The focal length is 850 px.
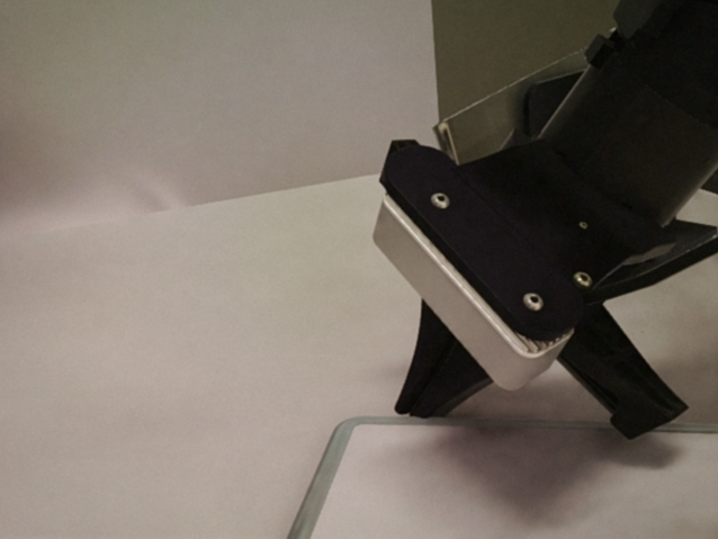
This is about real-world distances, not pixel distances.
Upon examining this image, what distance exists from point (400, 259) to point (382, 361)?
0.176 meters

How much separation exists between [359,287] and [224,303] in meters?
0.086

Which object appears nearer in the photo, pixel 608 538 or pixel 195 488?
pixel 608 538

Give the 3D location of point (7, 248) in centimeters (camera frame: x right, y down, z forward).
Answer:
(-28.8, -1.8, 69.6)

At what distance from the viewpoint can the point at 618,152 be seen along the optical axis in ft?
0.911

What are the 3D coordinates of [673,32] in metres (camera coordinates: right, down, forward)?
(0.097, -0.073, 0.261)

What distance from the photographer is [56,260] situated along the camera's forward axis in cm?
65.2

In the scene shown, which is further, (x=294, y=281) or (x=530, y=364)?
(x=294, y=281)

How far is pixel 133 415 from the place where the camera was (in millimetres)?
413

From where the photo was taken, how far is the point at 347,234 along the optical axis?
643 mm

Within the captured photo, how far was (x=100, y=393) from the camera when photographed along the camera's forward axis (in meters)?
0.438

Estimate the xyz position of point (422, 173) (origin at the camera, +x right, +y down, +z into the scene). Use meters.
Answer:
(0.020, -0.030, 0.268)

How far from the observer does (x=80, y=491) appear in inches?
14.05

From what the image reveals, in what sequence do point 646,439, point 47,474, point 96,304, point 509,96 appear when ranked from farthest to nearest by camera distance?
point 96,304, point 509,96, point 47,474, point 646,439

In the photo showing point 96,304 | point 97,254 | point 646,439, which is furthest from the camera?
point 97,254

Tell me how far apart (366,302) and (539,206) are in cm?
25.8

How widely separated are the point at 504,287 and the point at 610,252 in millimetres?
40

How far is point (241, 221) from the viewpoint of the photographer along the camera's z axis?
0.703m

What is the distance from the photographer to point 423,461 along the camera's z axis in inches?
13.07

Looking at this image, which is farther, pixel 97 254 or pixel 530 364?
pixel 97 254

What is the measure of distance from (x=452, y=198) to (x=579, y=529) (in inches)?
4.72

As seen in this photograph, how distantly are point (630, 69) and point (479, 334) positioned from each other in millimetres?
100

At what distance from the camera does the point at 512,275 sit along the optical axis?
0.817 feet
